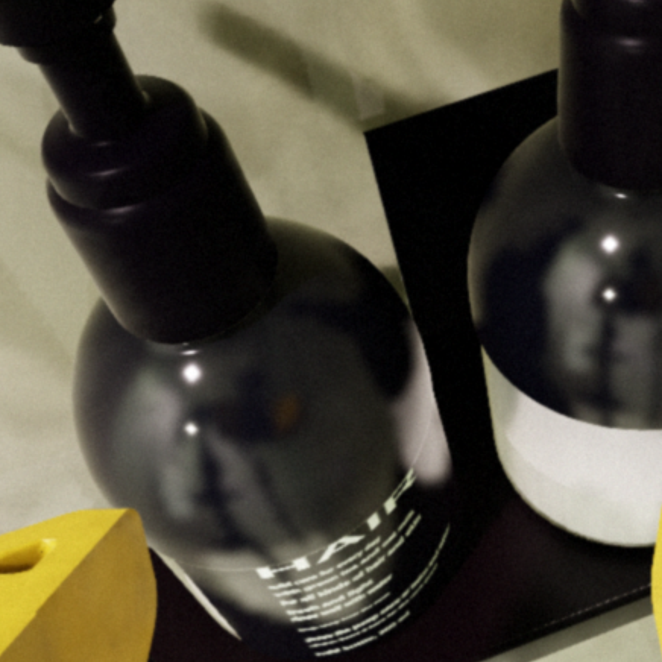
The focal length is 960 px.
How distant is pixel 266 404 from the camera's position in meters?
0.16

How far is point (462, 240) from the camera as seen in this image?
0.24m

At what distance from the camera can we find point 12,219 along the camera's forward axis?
8.29 inches

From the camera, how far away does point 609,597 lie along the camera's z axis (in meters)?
0.21

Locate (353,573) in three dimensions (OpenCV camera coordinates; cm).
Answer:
(0.5, 4.6, 18.7)

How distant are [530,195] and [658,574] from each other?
0.294 ft

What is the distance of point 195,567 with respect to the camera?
0.596 ft

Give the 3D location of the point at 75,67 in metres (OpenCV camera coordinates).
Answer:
(-0.032, -0.034, 0.125)

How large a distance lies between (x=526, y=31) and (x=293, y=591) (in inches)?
4.98

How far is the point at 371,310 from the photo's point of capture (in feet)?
0.56

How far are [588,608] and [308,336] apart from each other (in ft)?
0.32

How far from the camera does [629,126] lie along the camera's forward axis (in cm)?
14.4

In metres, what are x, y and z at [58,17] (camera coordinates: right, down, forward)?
(-0.032, -0.037, 0.116)

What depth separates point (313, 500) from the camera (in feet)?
0.54

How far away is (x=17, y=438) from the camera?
0.859 feet
